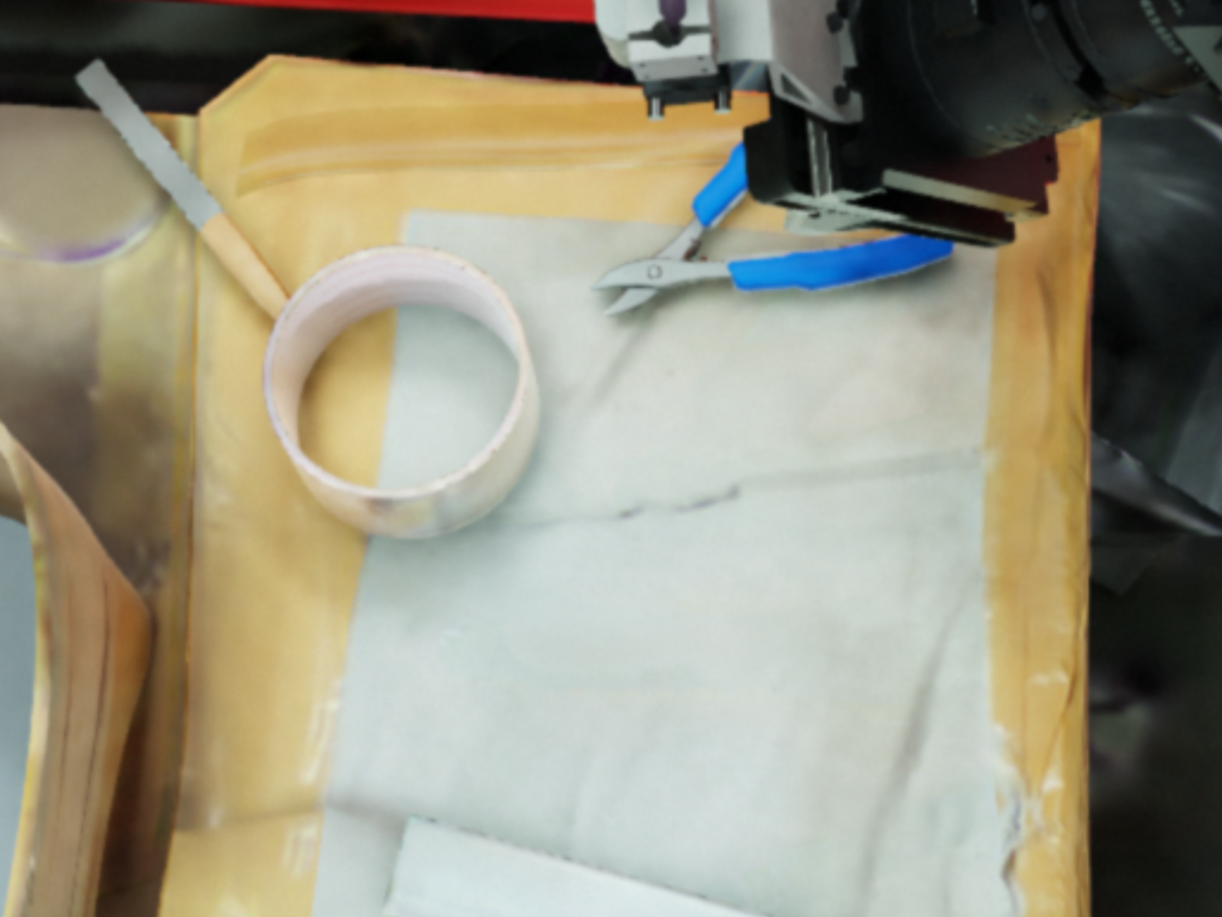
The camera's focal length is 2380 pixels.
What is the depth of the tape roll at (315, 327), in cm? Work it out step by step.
Actual size: about 9.8 cm
Edge pixels: (365, 250), (436, 535)
Size in the image = sqrt((436 - 365)^2 + (535 - 250)^2) = 294 px
Depth = focal length * actual size / size in the image = 2380 * 9.8 / 294 = 79.3 cm
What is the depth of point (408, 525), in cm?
78.2
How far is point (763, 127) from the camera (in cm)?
62.7
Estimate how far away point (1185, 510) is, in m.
1.27
